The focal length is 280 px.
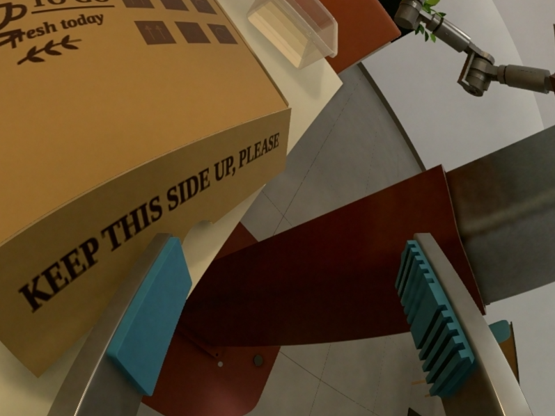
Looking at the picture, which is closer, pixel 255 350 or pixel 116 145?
pixel 116 145

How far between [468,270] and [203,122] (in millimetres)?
238

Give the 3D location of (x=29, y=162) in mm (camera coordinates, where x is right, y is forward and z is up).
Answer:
(-74, 61, 14)

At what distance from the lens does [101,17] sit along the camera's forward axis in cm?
9.2

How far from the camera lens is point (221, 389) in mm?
529

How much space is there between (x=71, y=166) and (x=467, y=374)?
0.392 ft

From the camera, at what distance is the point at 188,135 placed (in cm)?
11.1

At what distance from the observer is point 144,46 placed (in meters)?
0.108

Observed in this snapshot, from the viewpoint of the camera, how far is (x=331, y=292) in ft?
0.940

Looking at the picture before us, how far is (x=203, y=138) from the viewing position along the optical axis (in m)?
0.117

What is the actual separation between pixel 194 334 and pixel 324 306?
357mm

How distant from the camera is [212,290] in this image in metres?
0.441

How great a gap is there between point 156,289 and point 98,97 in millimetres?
72

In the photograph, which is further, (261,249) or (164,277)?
(261,249)

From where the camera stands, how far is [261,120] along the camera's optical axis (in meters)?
0.155

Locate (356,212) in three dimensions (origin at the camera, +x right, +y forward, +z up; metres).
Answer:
(0.096, 0.332, -0.005)

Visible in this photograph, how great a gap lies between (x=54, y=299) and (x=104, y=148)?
0.170ft

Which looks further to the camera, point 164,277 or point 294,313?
point 294,313

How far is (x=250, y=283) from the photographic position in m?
0.372

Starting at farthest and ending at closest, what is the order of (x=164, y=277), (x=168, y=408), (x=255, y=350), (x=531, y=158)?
(x=255, y=350) > (x=168, y=408) > (x=531, y=158) > (x=164, y=277)

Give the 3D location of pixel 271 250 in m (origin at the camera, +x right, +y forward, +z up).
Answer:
(-0.009, 0.414, -0.062)

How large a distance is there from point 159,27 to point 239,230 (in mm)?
656

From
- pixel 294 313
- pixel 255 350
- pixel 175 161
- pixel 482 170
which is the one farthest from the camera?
pixel 255 350
